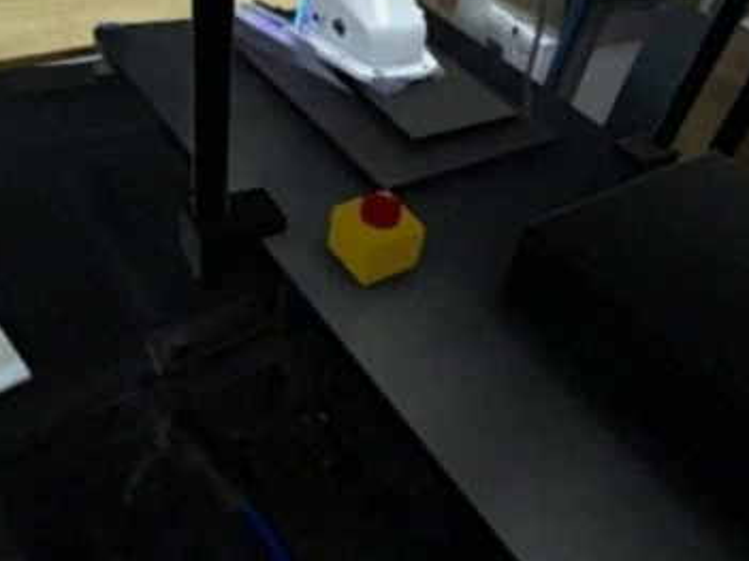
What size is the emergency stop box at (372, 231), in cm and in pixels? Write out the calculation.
True size: about 8.8 cm
Opposite edges: (346, 202), (404, 268)
Size in pixels = sqrt((404 - 346)^2 + (268 - 202)^2) = 88 px
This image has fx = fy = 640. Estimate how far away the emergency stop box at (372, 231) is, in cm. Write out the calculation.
Depth = focal length * true size / size in pixels = 640 * 8.8 / 88 = 64.0 cm
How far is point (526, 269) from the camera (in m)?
0.622
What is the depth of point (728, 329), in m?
0.553
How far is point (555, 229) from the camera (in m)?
0.611
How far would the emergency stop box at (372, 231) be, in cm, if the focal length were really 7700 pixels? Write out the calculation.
Depth = focal length * true size / size in pixels = 7700 * 8.8 / 88 = 770.0 cm
